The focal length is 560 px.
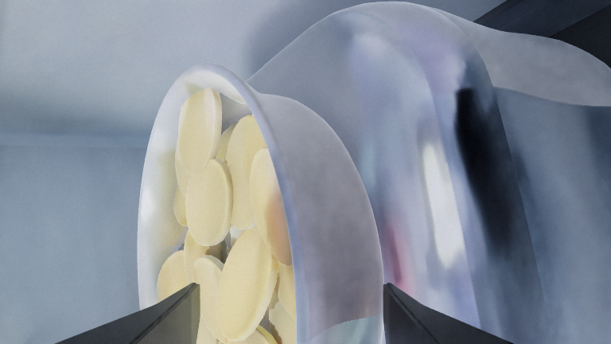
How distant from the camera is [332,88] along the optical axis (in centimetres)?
26.1

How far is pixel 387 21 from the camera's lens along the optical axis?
237 millimetres

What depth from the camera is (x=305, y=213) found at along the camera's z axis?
0.182 m

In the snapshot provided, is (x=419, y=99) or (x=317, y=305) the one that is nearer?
(x=317, y=305)

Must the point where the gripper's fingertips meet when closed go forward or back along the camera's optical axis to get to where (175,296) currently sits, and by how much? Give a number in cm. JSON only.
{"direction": "back", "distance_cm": 2.0}

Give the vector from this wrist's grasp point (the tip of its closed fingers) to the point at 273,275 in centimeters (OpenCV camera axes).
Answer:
(-0.7, -0.3, 2.8)

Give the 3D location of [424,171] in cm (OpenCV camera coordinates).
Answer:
(4.5, 0.0, 21.2)

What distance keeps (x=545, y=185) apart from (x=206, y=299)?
158 millimetres

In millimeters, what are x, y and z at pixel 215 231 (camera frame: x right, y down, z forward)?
(-39, 26, 244)

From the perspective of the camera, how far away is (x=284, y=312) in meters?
0.217

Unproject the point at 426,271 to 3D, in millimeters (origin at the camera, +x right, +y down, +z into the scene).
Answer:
(46, 37, 210)

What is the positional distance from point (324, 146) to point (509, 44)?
0.111m

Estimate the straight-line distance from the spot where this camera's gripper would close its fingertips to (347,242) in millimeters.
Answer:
30

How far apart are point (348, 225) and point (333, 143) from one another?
0.120 feet

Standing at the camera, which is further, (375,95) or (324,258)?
(375,95)

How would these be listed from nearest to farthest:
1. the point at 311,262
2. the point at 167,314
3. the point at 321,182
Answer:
1. the point at 167,314
2. the point at 311,262
3. the point at 321,182

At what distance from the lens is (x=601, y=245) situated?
23.9 centimetres

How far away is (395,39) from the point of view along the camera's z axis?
228mm

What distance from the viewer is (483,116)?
0.216 metres

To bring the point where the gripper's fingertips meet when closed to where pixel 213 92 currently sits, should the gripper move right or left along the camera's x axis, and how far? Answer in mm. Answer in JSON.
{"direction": "left", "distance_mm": 37}

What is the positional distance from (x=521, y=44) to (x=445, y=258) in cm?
12.7

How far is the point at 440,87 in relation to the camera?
0.215 metres

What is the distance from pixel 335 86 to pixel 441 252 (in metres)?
0.095

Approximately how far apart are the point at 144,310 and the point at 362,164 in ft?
0.402

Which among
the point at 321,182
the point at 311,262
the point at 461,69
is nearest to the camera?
the point at 311,262

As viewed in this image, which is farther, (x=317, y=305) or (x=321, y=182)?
(x=321, y=182)

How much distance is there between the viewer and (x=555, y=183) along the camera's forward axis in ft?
0.756
